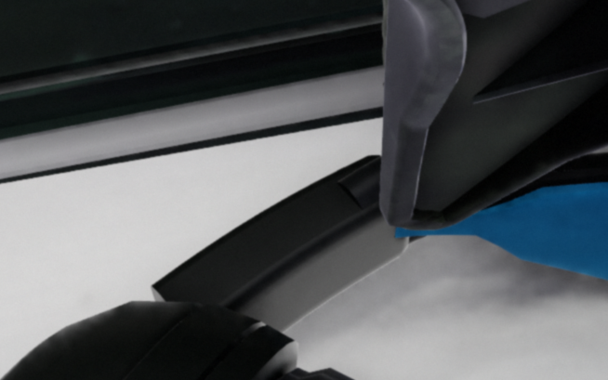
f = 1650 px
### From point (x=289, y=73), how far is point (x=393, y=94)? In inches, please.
6.3 inches.

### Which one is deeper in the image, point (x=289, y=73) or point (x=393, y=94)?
Point (x=289, y=73).

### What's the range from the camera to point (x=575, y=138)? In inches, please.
8.9 inches.

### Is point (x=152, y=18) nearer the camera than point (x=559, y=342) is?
No.

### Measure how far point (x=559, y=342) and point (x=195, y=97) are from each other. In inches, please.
4.1 inches.

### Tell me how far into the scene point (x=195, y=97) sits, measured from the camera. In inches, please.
14.5 inches.

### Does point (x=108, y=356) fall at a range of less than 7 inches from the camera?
No.

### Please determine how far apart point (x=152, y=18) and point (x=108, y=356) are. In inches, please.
5.6 inches.

